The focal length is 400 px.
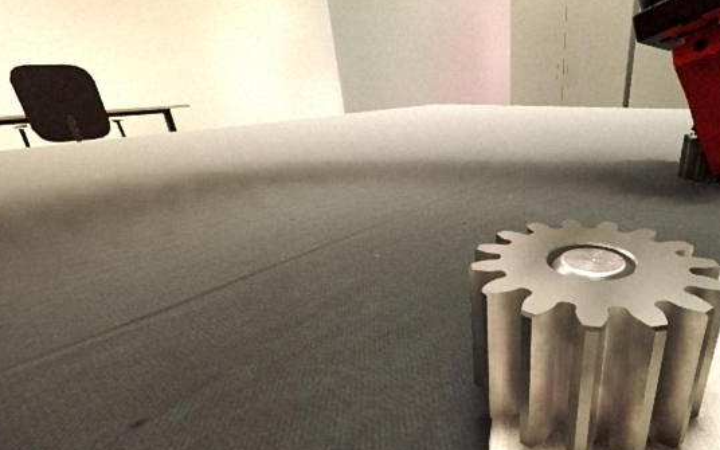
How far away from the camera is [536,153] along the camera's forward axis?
32.0cm

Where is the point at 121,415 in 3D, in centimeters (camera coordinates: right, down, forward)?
(-4.5, 4.2, 10.2)

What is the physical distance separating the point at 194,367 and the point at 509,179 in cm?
20.4

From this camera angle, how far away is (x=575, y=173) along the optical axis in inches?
9.58

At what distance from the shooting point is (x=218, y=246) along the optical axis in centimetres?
19.7

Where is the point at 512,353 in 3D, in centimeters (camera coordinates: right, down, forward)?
(2.6, 2.2, 5.9)

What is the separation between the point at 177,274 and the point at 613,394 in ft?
0.512

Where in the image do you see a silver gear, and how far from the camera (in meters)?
(559, 329), 0.052 meters

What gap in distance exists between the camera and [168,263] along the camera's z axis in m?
0.185

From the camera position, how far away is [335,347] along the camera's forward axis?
4.28 inches

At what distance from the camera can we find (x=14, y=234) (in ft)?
0.827

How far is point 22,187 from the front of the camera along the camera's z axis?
371 mm

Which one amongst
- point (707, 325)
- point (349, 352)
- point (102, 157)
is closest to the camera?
point (707, 325)

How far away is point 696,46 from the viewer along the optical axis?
17.1 cm

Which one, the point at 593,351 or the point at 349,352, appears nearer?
the point at 593,351

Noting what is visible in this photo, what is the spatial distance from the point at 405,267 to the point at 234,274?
6.1 centimetres

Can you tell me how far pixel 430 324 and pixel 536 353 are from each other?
0.196ft
